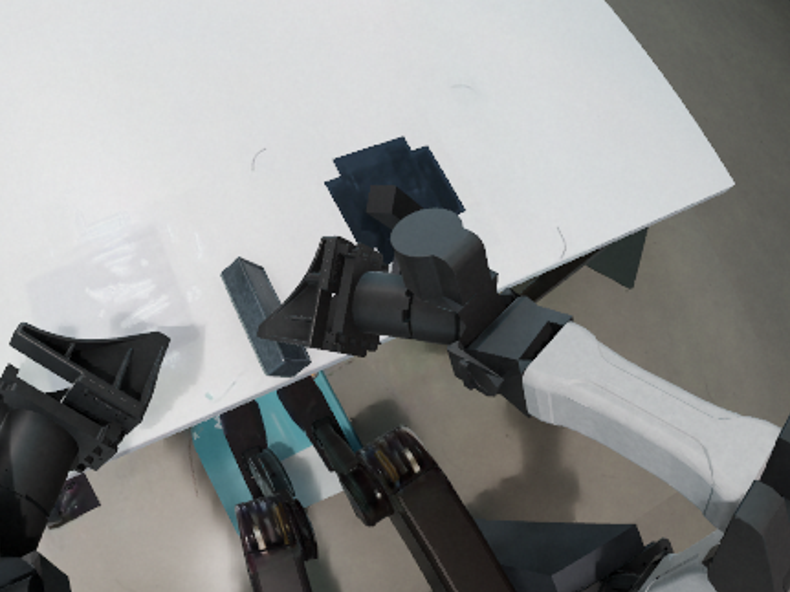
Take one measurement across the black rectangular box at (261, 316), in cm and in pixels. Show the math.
Actual size: about 13.5 cm
Edges: (232, 260), (292, 377)
Size in the image = sqrt((292 - 232)^2 + (377 - 260)^2) = 131 px
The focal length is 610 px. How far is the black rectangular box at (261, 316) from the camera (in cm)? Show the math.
Distance from the camera = focal length * actual size / size in the image = 610 * 13.5 / 131 = 62.9 cm
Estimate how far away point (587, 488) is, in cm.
141.8
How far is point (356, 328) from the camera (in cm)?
54.6
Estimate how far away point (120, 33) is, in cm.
73.4
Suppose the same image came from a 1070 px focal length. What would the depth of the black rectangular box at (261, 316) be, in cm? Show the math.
Distance from the camera = focal length * actual size / size in the image = 1070 * 13.5 / 131 = 110.3 cm
